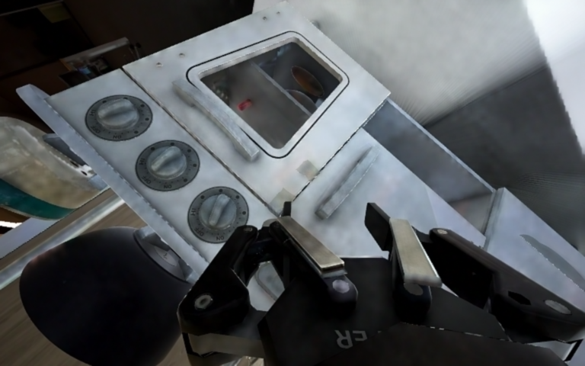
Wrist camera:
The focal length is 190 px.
find the forward offset of the point at 186,49 from the fingertips along the approach axis
Answer:
about 13.5 cm
I want to know the distance between the gripper fingertips and the point at 497,208.
Answer:
about 31.5 cm
The gripper tips — how far from the point at 298,27?
Answer:
about 32.8 cm
